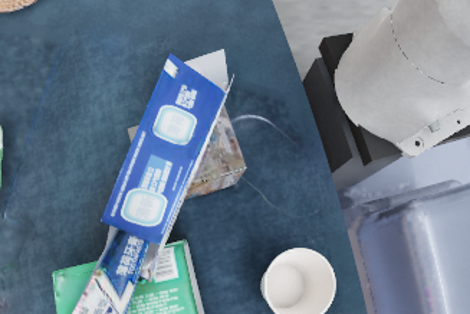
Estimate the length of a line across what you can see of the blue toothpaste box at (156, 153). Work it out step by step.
True size ≈ 6.5 cm
Opposite edges: (132, 143), (196, 169)
Apparent size = √((196 − 132)² + (169 − 143)²) = 69 px
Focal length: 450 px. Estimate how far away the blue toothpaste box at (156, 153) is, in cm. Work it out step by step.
Distance from the camera = focal length × true size / apparent size = 450 × 6.5 / 69 = 42.4 cm
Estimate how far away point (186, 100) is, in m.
0.417
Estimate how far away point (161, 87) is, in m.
0.420
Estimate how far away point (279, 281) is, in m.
0.496
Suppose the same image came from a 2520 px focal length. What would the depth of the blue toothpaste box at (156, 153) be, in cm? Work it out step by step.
Distance from the camera = focal length × true size / apparent size = 2520 × 6.5 / 69 = 237.4 cm
